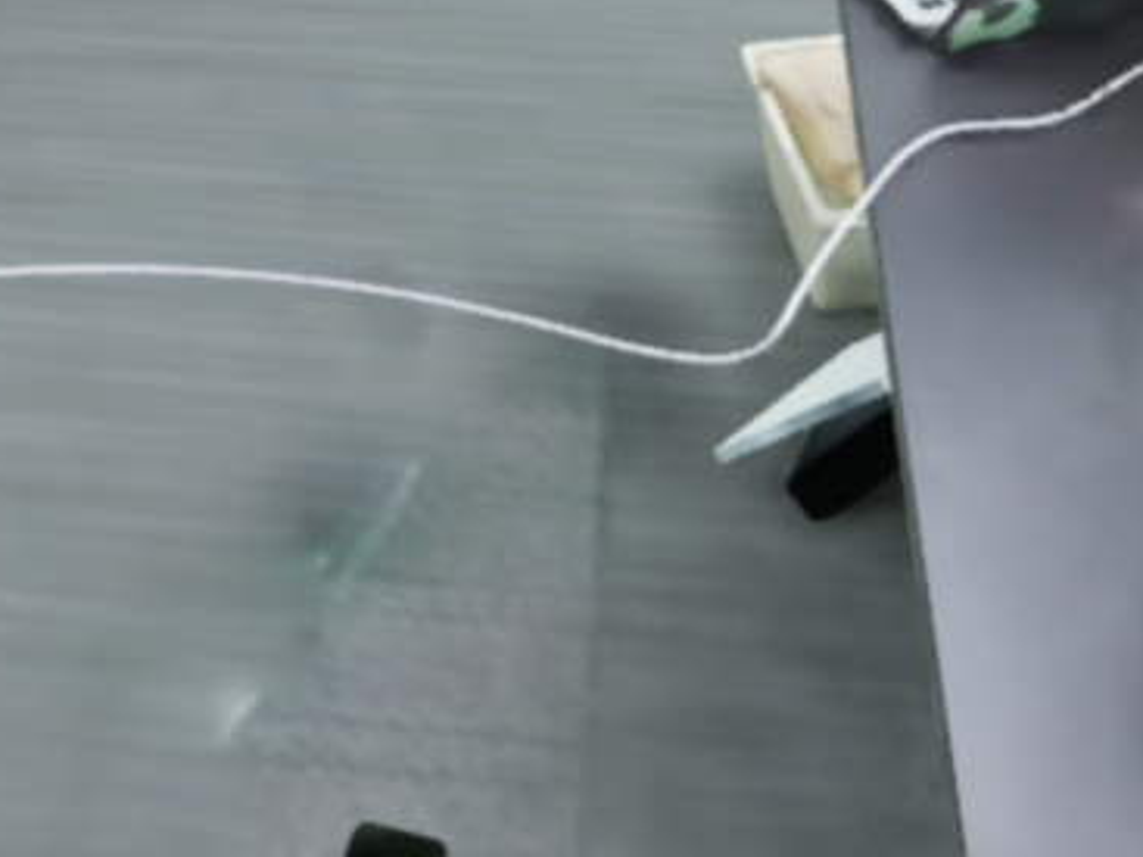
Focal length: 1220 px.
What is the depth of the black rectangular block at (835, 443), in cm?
128.7
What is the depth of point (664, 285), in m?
1.55
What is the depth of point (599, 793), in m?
1.10
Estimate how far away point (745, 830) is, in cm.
107.2
